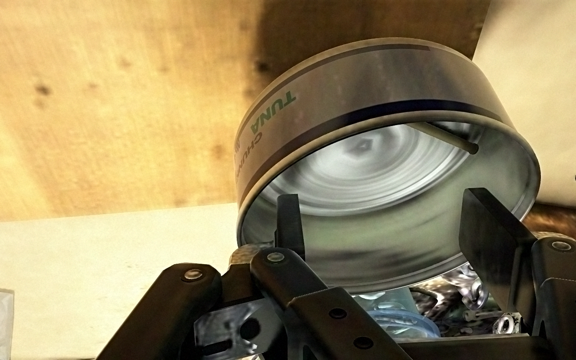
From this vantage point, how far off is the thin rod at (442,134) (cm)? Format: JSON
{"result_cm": 16.9}
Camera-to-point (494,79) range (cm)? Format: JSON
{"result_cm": 23.3}
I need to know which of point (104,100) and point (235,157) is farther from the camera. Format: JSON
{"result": "point (104,100)"}
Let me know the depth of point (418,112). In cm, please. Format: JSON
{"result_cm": 12.1}
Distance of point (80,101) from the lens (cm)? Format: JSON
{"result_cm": 18.7}
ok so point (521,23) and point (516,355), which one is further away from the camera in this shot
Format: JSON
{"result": "point (521,23)"}
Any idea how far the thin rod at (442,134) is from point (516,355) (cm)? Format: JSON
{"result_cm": 8.8}
